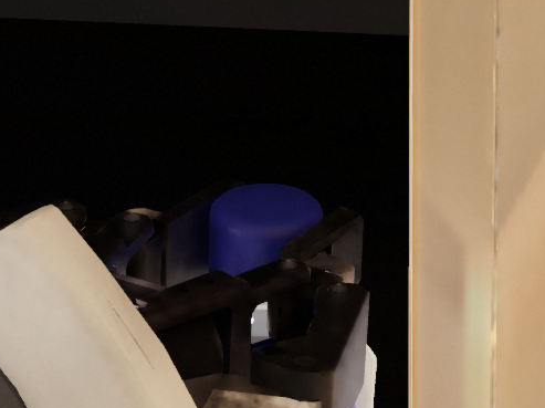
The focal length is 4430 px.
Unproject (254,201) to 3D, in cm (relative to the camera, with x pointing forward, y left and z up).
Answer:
(120.5, 0.5, 0.1)

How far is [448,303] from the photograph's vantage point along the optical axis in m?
0.762

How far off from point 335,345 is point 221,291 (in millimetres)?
38

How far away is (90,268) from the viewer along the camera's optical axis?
3.333ft

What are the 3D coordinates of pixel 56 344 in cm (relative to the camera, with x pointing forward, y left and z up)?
(101.1, 4.9, -3.2)

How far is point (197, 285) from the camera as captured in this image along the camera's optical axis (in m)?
1.143

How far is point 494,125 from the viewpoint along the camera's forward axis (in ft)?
2.431

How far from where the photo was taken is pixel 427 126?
74.9cm

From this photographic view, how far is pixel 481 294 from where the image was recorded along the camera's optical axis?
0.757m

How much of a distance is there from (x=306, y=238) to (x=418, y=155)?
0.435 meters

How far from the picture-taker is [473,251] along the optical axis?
755 millimetres

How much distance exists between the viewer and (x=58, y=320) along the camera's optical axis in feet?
3.315

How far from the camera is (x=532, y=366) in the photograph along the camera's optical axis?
77.8 centimetres

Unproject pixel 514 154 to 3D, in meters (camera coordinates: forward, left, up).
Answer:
(0.752, -0.041, 0.008)
